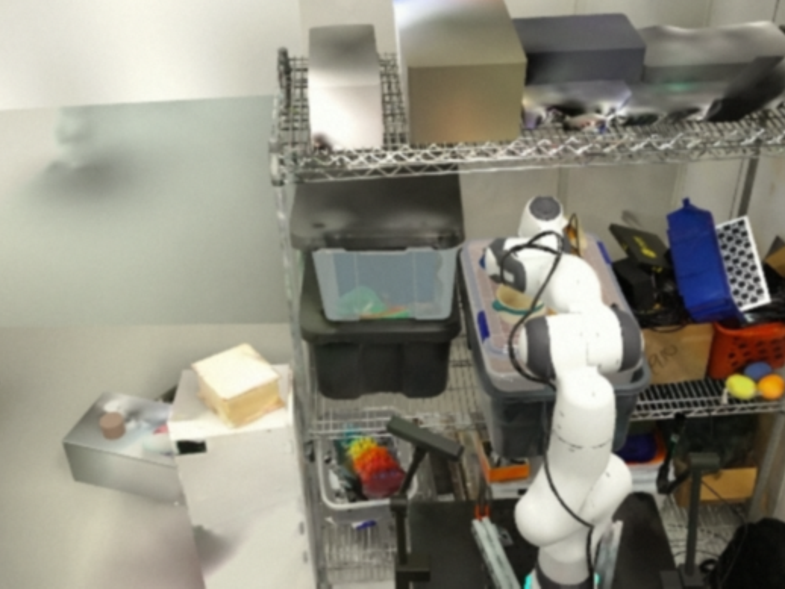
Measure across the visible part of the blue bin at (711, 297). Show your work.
Physical span ~ 33.7 cm
Opposite edges: (681, 209), (717, 320)
Span in pixels = sqrt((717 - 681)**2 + (320 - 209)**2) = 117 px
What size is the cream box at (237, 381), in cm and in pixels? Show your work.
Physical span ~ 19.4 cm
Opposite edges: (224, 351), (253, 419)
Span in pixels = sqrt((253 - 224)**2 + (419 - 351)**2) = 74 px
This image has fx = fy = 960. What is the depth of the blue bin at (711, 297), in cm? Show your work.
Distance from the camera = focal length * physical span / span in pixels = 960 * 33.7 / 117 = 276.5 cm
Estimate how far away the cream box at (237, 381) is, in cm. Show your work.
Distance from the camera = focal length * physical span / span in pixels = 960 * 19.4 / 74 = 251.7 cm
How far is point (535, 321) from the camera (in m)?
1.691
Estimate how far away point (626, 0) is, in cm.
310.0
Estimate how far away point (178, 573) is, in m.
3.023
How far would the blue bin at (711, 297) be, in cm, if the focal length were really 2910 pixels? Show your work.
Distance from the camera = focal length * physical span / span in pixels = 2910 * 33.7 / 117 = 838.2 cm
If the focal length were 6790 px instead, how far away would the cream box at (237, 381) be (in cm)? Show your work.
Distance from the camera = focal length * physical span / span in pixels = 6790 * 19.4 / 74 = 1780.1 cm
